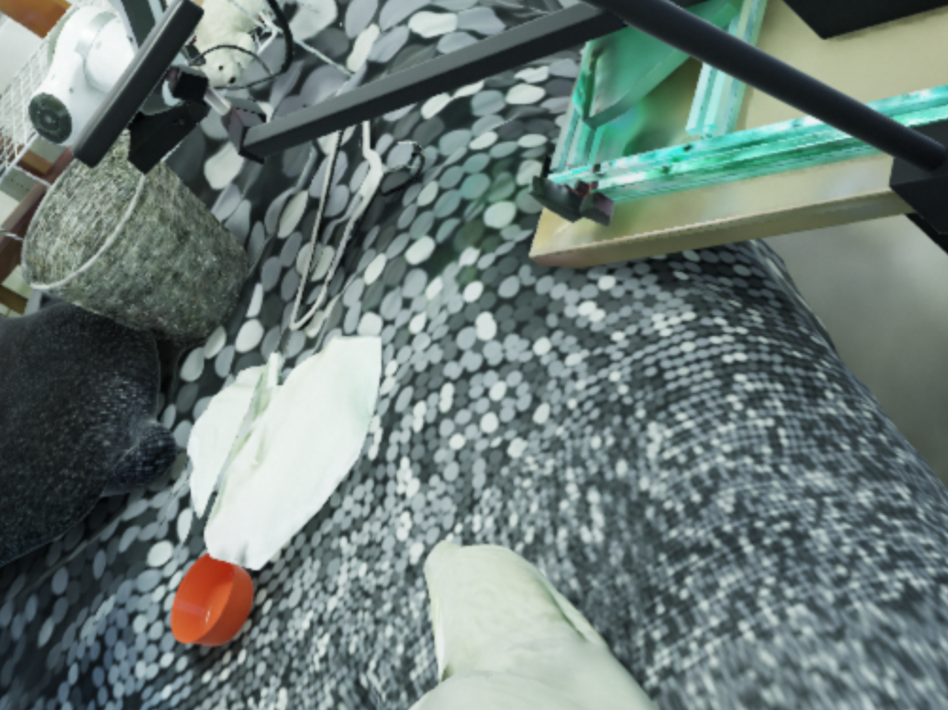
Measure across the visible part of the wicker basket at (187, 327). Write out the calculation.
Actual size ≈ 23.3 cm
Edges: (90, 309), (190, 190)
Apparent size = √((190 - 90)² + (309 - 190)²) = 155 px
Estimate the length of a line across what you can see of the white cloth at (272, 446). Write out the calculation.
Actual size ≈ 29.6 cm
Edges: (213, 505), (381, 338)
Apparent size = √((381 - 213)² + (505 - 338)²) = 237 px
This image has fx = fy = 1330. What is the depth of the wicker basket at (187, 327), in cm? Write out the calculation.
Depth = focal length × actual size / apparent size = 1330 × 23.3 / 155 = 199.9 cm
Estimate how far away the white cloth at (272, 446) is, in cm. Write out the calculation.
Depth = focal length × actual size / apparent size = 1330 × 29.6 / 237 = 166.1 cm
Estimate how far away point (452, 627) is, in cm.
122.2
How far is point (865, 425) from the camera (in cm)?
135.9
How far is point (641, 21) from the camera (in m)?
0.94
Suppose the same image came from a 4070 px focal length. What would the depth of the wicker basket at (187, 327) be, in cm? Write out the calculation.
Depth = focal length × actual size / apparent size = 4070 × 23.3 / 155 = 611.8 cm
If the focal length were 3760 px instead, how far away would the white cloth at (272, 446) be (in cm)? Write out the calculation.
Depth = focal length × actual size / apparent size = 3760 × 29.6 / 237 = 469.6 cm
